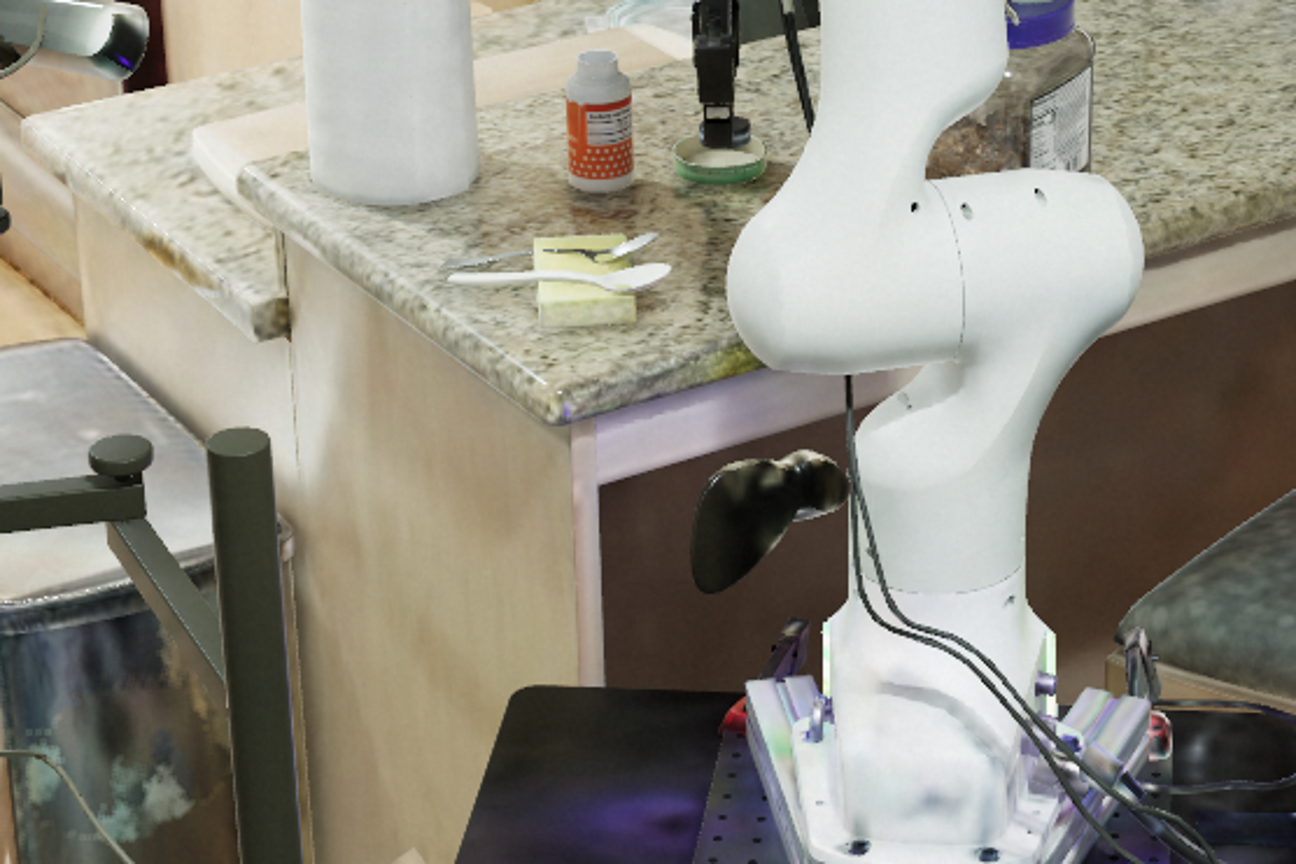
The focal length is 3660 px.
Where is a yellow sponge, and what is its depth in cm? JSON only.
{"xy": [583, 301], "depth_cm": 257.2}
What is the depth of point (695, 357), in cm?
254.6
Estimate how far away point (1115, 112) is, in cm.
294.3
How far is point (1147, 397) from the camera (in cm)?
346.2
